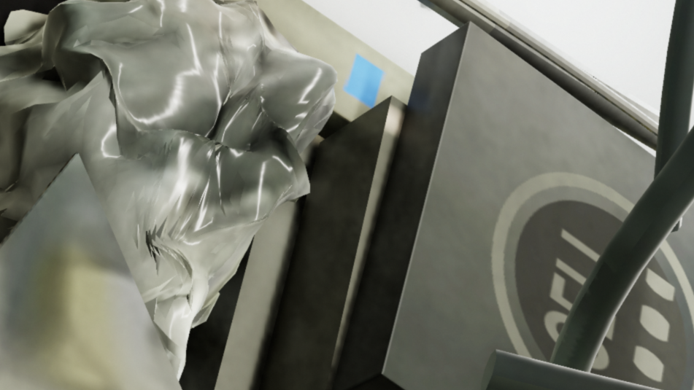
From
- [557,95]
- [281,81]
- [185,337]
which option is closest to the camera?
[185,337]

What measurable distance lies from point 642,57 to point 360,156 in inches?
4.99

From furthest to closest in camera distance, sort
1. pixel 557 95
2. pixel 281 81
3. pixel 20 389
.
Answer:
pixel 557 95, pixel 281 81, pixel 20 389

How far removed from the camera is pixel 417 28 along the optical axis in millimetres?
409

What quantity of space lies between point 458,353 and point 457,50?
57mm

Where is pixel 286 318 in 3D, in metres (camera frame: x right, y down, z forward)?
(-0.010, 0.021, 0.337)

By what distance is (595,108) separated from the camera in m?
0.36

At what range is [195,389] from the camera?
0.33 metres

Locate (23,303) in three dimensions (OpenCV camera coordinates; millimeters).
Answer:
(-47, 16, 289)

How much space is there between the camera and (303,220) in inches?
13.81

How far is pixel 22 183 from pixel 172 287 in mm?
32

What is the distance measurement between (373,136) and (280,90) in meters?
0.02

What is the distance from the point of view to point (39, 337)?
0.29 metres

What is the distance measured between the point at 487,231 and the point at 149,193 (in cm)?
5.7

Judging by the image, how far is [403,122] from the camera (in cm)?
34.5

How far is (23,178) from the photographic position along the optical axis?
0.32m

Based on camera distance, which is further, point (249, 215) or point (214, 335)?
point (214, 335)

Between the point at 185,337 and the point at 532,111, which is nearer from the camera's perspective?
the point at 185,337

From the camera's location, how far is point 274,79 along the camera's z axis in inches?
12.99

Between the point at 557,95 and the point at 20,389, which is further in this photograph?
the point at 557,95

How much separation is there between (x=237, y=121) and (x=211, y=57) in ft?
0.04

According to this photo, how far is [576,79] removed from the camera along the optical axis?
362 millimetres

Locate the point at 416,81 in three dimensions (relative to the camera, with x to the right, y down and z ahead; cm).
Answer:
(1.2, -2.0, 34.9)
